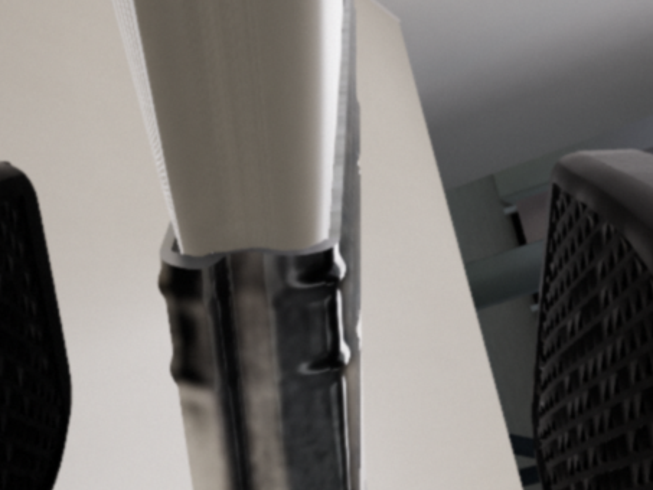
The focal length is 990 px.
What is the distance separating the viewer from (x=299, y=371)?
62 millimetres

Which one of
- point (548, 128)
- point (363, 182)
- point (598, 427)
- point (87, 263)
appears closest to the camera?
point (598, 427)

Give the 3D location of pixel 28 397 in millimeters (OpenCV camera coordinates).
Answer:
(-20, 10, 68)

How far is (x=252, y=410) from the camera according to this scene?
0.06 metres

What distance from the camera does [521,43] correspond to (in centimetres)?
93.6

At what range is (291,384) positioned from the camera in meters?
0.06

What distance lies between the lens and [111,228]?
0.36 meters

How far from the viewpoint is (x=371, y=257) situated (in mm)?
589

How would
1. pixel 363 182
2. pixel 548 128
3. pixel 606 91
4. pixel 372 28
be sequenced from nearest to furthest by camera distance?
pixel 363 182 → pixel 372 28 → pixel 606 91 → pixel 548 128

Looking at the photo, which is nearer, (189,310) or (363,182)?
(189,310)

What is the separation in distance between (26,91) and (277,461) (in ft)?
0.98

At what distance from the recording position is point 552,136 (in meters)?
1.33

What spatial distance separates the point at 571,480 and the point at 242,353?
23 mm

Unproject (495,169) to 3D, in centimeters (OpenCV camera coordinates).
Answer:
(24.7, -11.1, 144.2)

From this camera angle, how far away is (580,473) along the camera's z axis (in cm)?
6.1

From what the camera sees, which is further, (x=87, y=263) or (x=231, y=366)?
(x=87, y=263)

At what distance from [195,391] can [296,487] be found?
0.01 metres

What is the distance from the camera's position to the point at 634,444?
5.1cm

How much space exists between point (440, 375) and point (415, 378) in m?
0.05

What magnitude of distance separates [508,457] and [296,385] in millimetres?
689

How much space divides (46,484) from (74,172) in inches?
11.40

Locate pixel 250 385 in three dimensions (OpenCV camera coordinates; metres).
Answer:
(-0.005, 0.009, 0.063)

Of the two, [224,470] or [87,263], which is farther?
[87,263]
